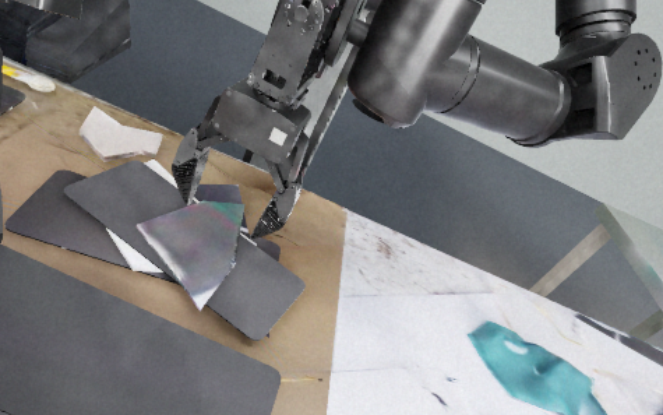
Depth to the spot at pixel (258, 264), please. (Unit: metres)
0.532 metres.

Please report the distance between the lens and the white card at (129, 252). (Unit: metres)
0.470 metres.

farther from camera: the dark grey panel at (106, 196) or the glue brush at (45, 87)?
The glue brush.

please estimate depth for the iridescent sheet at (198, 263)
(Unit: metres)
0.491 metres.

